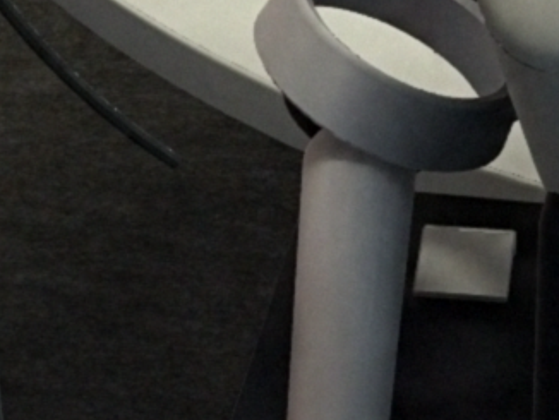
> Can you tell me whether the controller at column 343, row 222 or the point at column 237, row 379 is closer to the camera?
The controller at column 343, row 222, by the look of it.
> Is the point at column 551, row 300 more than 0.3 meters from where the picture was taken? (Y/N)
Y
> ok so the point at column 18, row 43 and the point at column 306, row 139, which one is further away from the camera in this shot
The point at column 18, row 43 sits farther back.
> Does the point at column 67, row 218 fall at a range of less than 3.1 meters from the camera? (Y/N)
Y
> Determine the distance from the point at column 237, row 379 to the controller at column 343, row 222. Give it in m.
My estimate is 1.38 meters.
